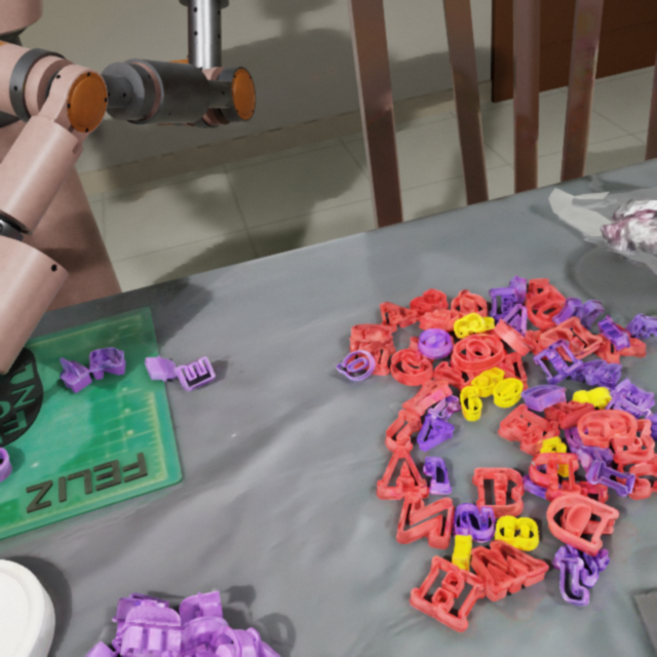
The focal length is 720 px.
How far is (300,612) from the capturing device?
0.412 meters

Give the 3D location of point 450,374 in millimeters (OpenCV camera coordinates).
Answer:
(91, 34, 536)

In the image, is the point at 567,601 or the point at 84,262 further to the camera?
the point at 84,262

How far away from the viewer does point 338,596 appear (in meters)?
0.417

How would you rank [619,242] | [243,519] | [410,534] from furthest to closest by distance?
[619,242] > [243,519] > [410,534]

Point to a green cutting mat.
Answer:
(74, 439)

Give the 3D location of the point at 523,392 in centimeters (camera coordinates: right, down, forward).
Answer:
(13.8, 4.6, 51.2)

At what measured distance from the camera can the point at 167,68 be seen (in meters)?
0.691

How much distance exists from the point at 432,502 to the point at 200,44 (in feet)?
2.074

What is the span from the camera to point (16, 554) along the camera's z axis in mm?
469

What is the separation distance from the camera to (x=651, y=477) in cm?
45.4

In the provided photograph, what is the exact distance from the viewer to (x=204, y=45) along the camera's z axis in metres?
0.851

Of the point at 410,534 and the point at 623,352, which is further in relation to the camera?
the point at 623,352

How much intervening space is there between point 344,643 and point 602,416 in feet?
0.713

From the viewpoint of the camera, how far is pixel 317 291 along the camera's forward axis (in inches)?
25.86

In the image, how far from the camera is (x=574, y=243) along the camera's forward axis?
66.4 centimetres

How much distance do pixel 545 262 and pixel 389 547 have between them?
1.068 ft

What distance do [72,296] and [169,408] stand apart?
2.097ft

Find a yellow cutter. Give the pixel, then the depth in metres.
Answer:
(457, 326), 0.575 metres
